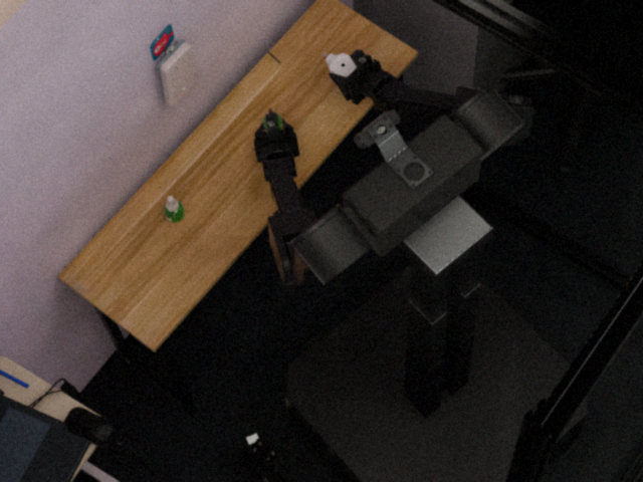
* **the white power strip @ <171, 77> z-depth:** 3.1 m
* **the surface at <80, 448> z-depth:** 3.0 m
* **the surface at <493, 242> z-depth:** 3.9 m
* **the surface at <7, 88> z-depth:** 2.6 m
